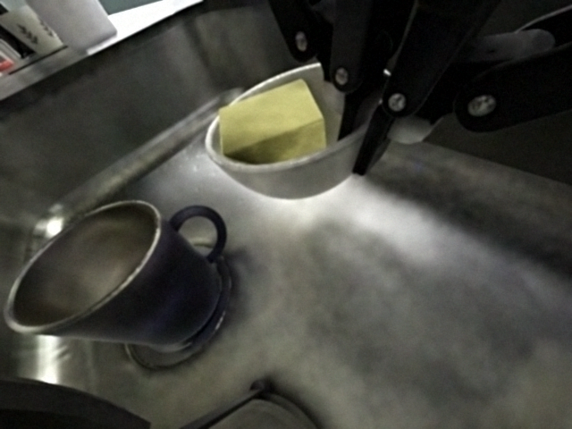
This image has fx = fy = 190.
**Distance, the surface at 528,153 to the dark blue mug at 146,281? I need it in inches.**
About 10.5 inches.

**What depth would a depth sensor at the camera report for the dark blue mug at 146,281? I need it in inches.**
About 4.3 inches.

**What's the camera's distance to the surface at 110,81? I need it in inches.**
About 10.3 inches.

